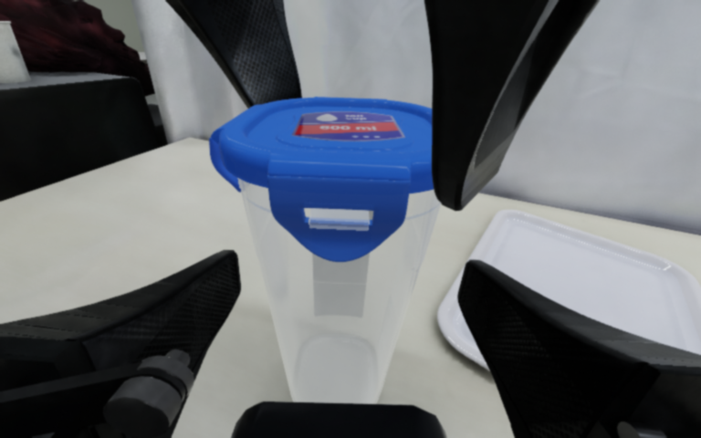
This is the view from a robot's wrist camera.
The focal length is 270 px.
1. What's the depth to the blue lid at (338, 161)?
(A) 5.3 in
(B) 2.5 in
B
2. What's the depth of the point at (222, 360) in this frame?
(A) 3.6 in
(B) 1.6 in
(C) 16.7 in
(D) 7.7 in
D
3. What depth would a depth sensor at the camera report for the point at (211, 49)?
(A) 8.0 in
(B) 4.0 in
B
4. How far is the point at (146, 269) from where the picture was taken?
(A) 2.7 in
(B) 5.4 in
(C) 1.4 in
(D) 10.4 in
D
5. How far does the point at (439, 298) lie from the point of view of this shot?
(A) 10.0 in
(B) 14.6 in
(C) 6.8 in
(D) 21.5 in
A
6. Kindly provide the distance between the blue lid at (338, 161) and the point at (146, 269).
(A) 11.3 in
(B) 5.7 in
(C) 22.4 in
A
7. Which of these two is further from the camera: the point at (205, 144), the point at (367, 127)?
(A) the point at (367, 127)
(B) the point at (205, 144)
B
